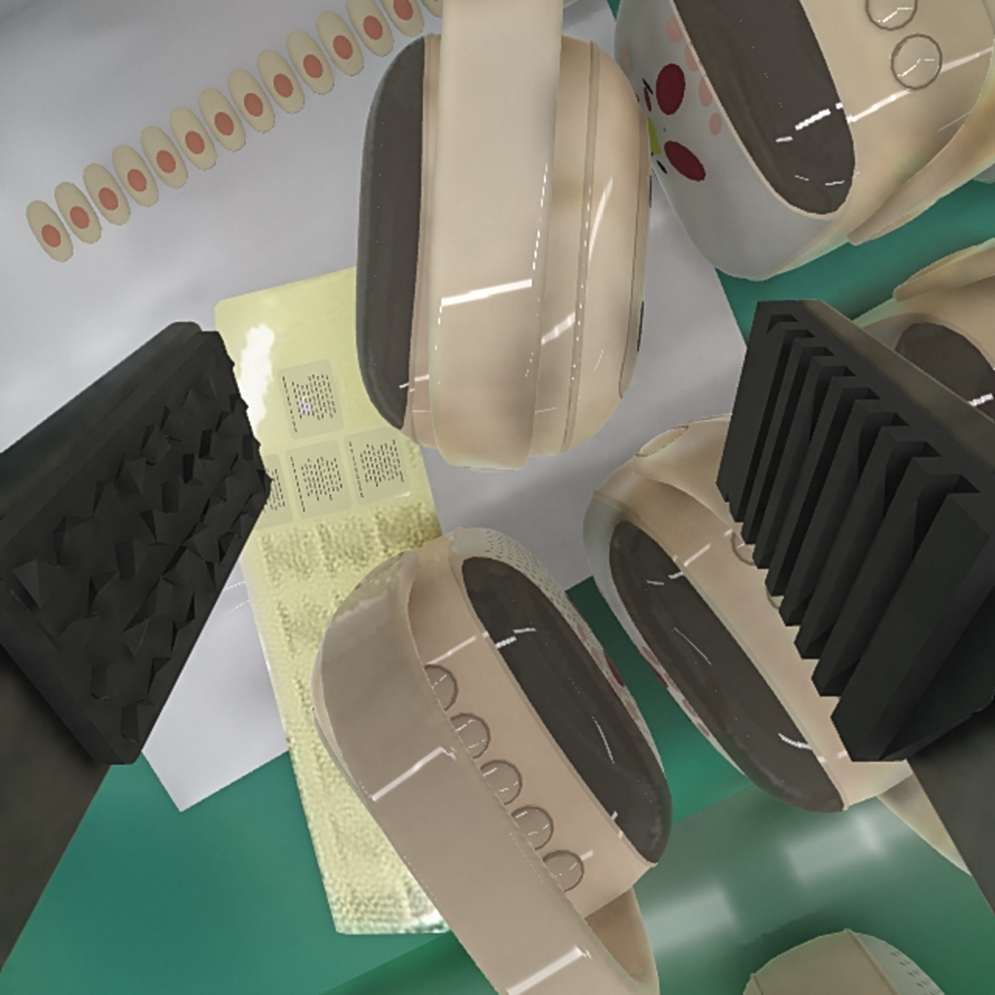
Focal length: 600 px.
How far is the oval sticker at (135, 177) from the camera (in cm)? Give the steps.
True size ≈ 2.5 cm
Edges: (117, 146), (152, 204)
Size in the image = √((152 - 117)² + (204 - 146)²) = 68 px
Distance = focal length × true size / size in the image = 600 × 2.5 / 68 = 22.1 cm
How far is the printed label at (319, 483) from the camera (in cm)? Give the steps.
True size ≈ 2.6 cm
Edges: (310, 444), (326, 514)
Size in the image = √((326 - 310)² + (514 - 444)²) = 72 px
Distance = focal length × true size / size in the image = 600 × 2.6 / 72 = 21.7 cm
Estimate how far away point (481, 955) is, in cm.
10.8
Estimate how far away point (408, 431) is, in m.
0.15
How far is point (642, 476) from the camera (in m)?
0.16
